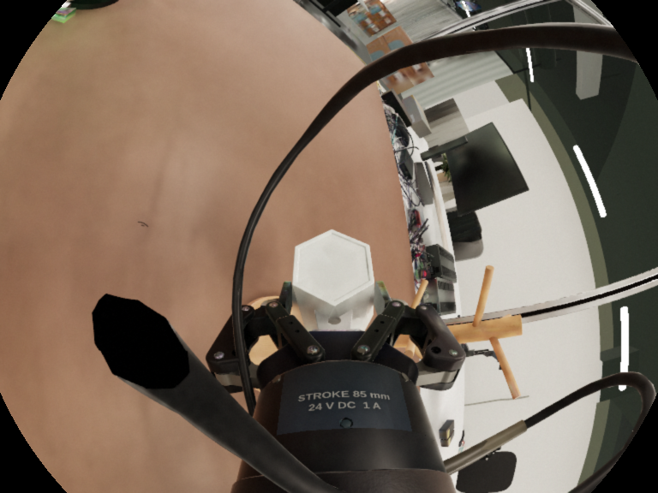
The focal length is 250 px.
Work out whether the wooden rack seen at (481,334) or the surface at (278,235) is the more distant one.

the surface at (278,235)

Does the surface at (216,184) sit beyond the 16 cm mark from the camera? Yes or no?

yes

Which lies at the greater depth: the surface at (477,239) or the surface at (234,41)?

the surface at (477,239)

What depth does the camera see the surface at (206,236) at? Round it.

28 cm

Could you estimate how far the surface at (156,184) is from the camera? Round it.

24 cm

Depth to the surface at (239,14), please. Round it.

40 cm

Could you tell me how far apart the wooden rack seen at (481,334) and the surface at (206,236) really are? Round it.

35 cm

